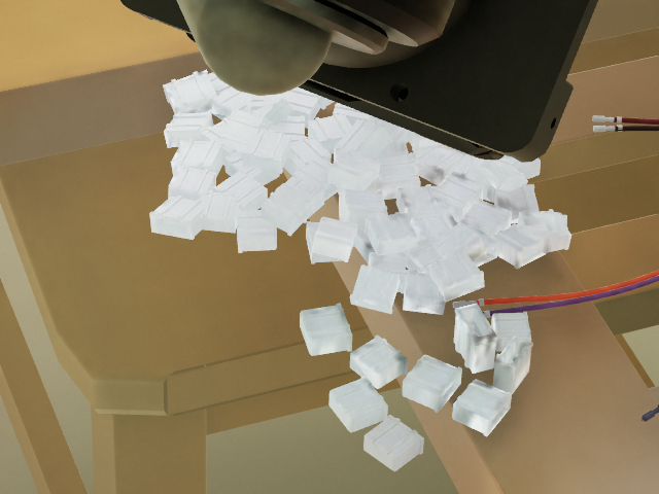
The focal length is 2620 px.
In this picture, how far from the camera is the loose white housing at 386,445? ~56.3 cm
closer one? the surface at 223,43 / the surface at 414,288 the surface at 223,43
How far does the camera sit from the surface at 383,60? ~54.6 cm
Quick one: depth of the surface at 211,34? ~44.6 cm
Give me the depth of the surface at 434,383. ~57.6 cm
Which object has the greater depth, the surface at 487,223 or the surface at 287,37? the surface at 487,223
